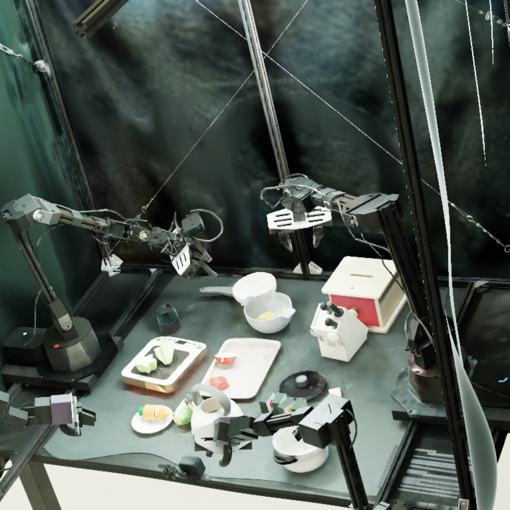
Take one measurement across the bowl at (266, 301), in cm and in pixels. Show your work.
Physical size ~ 11.6 cm
Opposite edges: (247, 319), (291, 303)
Size in pixels = sqrt((291 - 247)**2 + (319 - 303)**2) = 47 px
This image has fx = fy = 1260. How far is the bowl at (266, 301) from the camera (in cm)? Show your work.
Distance from the camera = focal length * physical size / size in pixels = 1260 * 11.6 / 47 = 311.0 cm
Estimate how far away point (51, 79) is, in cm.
321.8
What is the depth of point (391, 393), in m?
2.73
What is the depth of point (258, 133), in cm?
309.2
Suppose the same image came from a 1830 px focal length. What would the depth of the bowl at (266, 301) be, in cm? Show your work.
Distance from the camera = focal length * physical size / size in pixels = 1830 * 11.6 / 47 = 451.7 cm
